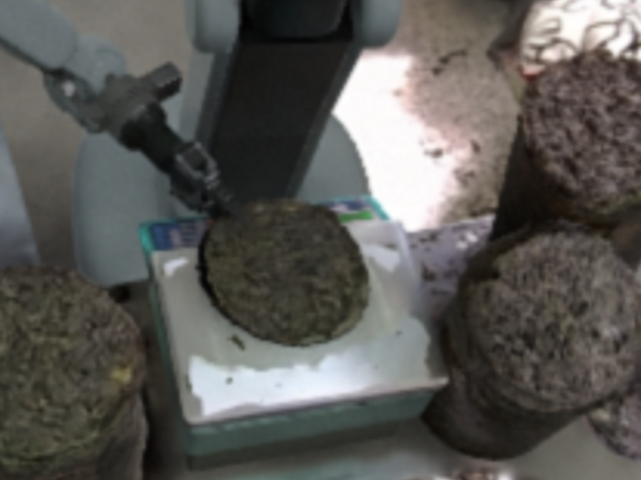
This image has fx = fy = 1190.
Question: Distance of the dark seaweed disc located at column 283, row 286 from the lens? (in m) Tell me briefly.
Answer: Around 1.45 m.

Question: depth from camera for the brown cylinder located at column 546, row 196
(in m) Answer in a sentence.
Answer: I'd estimate 1.40 m.

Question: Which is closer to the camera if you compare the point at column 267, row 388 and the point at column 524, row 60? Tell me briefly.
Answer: Looks like the point at column 267, row 388.

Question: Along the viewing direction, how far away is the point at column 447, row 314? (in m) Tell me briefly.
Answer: Somewhere near 1.44 m.

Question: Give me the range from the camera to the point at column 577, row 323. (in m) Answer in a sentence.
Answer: I'd say 1.35 m.

